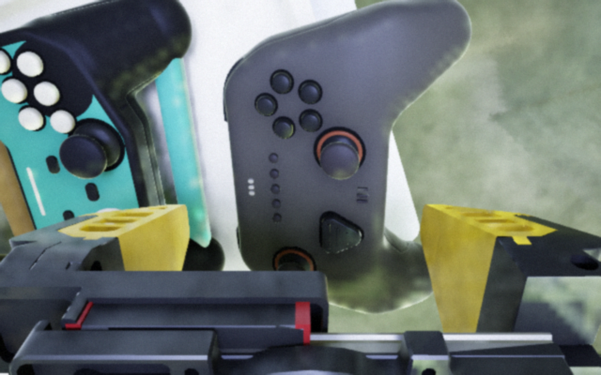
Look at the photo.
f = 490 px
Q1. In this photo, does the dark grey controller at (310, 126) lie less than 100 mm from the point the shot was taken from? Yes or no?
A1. no

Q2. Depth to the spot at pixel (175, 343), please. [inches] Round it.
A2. 3

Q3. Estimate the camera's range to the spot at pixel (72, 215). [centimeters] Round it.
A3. 22

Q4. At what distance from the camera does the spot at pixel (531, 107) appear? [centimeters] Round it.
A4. 75

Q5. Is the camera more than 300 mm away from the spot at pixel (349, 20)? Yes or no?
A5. no

